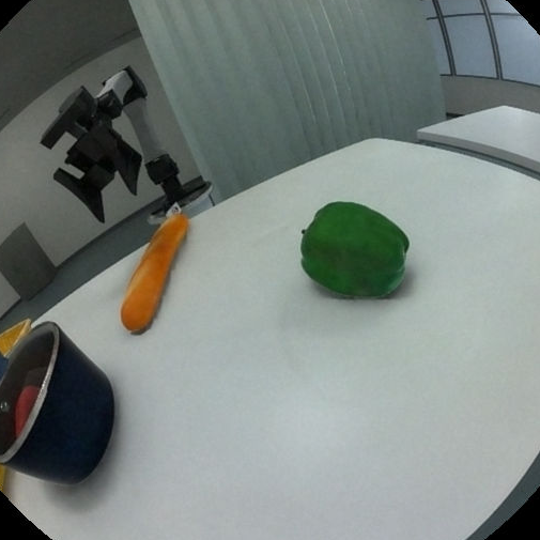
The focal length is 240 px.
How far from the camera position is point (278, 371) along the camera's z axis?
18.2 centimetres

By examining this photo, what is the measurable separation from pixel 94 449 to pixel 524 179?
0.699m

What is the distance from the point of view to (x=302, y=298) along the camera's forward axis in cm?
23.3

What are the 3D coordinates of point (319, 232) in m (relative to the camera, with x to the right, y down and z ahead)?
(0.040, -0.030, 0.192)

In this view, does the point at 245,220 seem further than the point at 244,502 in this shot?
Yes

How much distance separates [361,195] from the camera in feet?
1.143

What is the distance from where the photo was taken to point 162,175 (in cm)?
62.5

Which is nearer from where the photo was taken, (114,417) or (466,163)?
(114,417)

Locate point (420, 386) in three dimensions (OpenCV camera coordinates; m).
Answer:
(0.104, 0.082, 0.133)

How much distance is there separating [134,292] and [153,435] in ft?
0.587

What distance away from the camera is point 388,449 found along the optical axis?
11.0 centimetres

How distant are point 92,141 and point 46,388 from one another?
0.329 m

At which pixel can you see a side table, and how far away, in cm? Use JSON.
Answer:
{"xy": [507, 142], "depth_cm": 35.8}

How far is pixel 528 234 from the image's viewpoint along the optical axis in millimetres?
171

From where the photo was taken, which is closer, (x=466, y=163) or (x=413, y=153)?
(x=466, y=163)

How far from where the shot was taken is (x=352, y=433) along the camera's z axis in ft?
0.419

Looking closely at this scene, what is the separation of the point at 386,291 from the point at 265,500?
0.614 ft

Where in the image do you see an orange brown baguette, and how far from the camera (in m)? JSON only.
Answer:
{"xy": [151, 261], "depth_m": 0.325}

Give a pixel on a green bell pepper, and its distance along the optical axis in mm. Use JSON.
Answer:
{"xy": [349, 246], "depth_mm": 181}

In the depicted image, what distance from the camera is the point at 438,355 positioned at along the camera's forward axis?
14.3cm

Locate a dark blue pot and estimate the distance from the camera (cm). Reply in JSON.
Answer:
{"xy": [88, 400], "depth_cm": 15.2}

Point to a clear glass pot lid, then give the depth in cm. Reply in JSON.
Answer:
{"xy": [37, 351], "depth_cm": 13.6}
